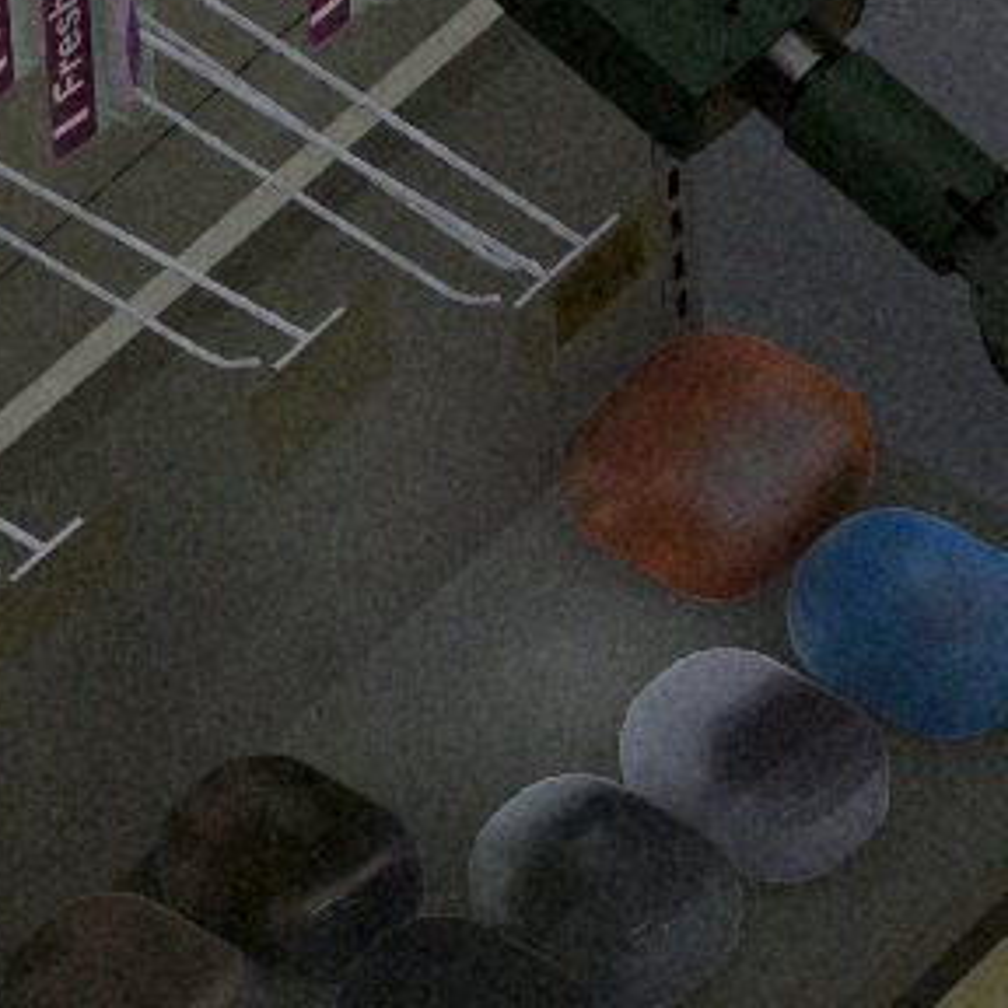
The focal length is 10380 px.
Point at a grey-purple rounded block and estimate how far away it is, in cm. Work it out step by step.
Pixel: (750, 740)
Opposite edges: (654, 679), (864, 840)
Size in the image = sqrt((864 - 654)^2 + (840 - 679)^2) = 265 px
Actual size: about 11.4 cm
Distance = focal length * actual size / size in the image = 10380 * 11.4 / 265 = 446.5 cm
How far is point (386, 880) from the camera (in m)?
4.386
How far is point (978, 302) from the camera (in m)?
3.556
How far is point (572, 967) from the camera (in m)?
4.361
